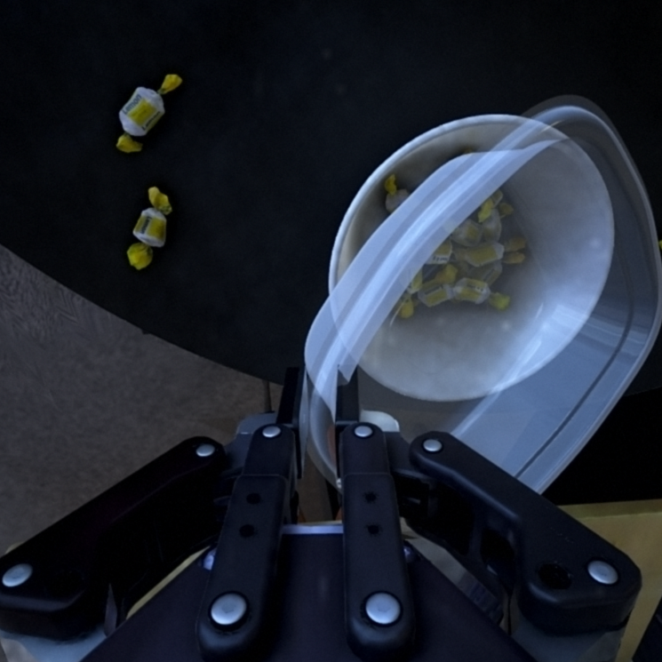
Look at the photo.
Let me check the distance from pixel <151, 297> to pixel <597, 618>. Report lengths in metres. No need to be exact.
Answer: 0.30 m
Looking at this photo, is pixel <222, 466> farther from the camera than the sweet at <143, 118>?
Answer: no
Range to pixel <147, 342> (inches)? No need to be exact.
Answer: 45 in
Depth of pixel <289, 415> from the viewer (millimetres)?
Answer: 153 mm
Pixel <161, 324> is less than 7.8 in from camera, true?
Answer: no
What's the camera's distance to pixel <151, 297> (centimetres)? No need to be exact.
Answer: 34 cm
